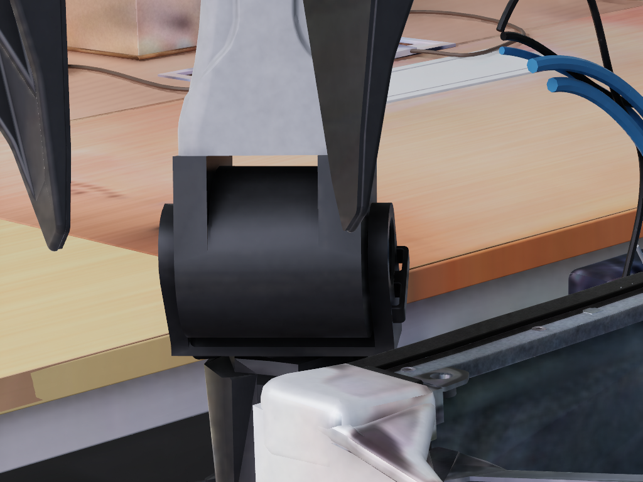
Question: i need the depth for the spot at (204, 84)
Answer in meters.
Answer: 0.90 m

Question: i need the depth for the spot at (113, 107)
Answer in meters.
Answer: 2.31 m

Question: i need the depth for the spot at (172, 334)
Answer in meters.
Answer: 0.94 m

